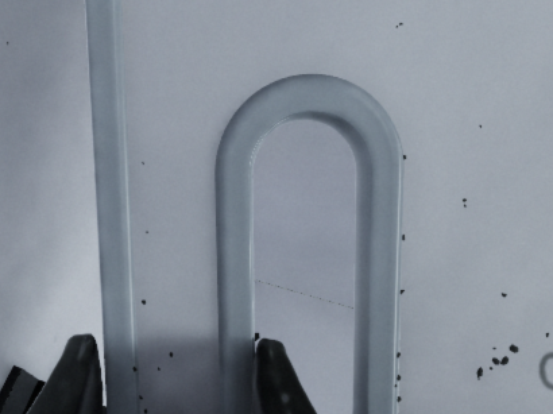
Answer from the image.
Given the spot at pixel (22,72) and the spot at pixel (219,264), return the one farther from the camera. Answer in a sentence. I'd go with the spot at pixel (22,72).
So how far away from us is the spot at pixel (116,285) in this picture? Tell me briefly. Looks like 122 mm.
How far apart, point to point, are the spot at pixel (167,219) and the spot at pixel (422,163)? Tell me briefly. Around 57 mm.
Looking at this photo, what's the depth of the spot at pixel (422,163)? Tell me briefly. About 133 mm from the camera.
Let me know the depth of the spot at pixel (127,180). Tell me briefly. Depth: 123 mm.
